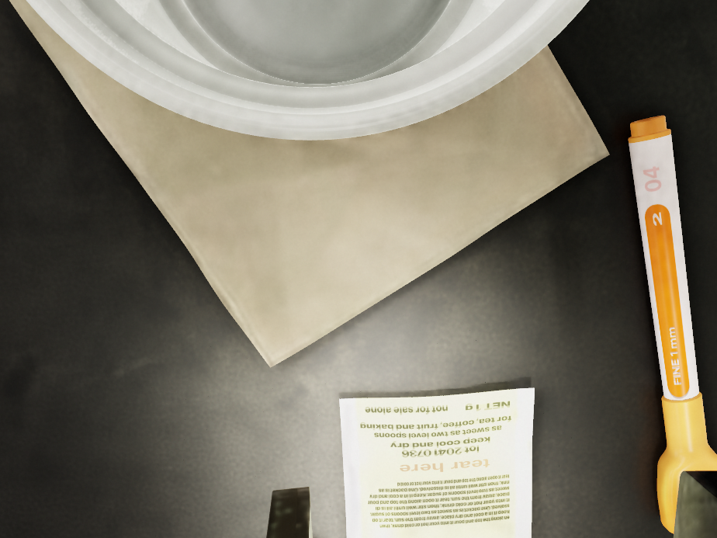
From the wrist camera, does the orange marker at x=650, y=187 show up left or right of the gripper?
Right.

Is the target, the point at x=583, y=80, left or right of where the fingers are?
Right.

the white sachet less than 40 millimeters from the end effector fingertips
True or false?
False.

Along the approach vector, what's the offset from the TCP to the orange marker at x=650, y=187?
62 millimeters.

how far in front of the tool tip is the point at x=586, y=115, along the approach
68 millimeters.

Distance of the point at x=8, y=19 from the gripper fingertips?
167 millimeters.

Give the depth of the point at x=583, y=80 relative to the camera.
213 millimeters.

Is it a move to the right to line the TCP up with the point at x=586, y=115? True or false?
True.

